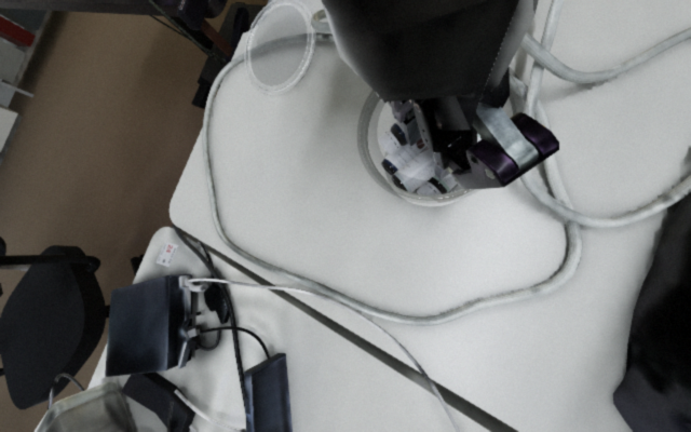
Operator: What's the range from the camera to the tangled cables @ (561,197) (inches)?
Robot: About 8 in.
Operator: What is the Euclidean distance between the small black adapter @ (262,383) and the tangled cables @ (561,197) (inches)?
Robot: About 13 in.
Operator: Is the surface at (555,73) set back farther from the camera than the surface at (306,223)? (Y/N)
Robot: N.
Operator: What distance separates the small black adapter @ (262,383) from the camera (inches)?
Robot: About 10 in.
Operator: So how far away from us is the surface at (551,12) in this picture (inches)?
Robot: About 8 in.
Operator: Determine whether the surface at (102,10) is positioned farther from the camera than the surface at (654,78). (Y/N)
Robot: Y.
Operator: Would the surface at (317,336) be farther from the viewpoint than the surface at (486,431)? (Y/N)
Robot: Y.
